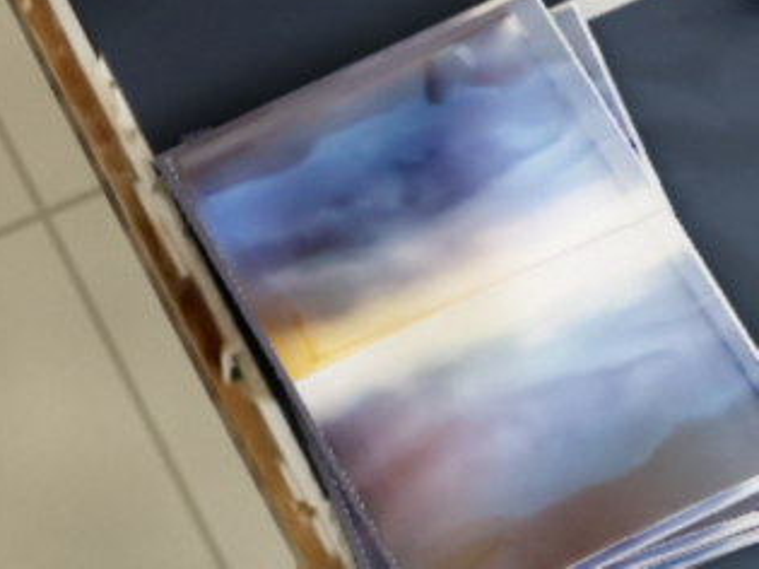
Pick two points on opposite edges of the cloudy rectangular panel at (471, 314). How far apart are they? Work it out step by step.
Actual span ≈ 15.4 cm
Endpoints: (299, 414), (666, 202)
Span in pixels = √((666 − 299)² + (414 − 202)²) = 424 px
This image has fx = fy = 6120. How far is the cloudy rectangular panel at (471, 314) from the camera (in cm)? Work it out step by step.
Distance = focal length × actual span ÷ span in pixels = 6120 × 15.4 ÷ 424 = 222.3 cm
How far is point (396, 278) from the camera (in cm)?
216.9
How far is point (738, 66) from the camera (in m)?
2.211
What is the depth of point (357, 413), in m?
2.146
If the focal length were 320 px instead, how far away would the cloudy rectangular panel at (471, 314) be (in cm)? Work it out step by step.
Distance = focal length × actual span ÷ span in pixels = 320 × 15.4 ÷ 424 = 11.6 cm
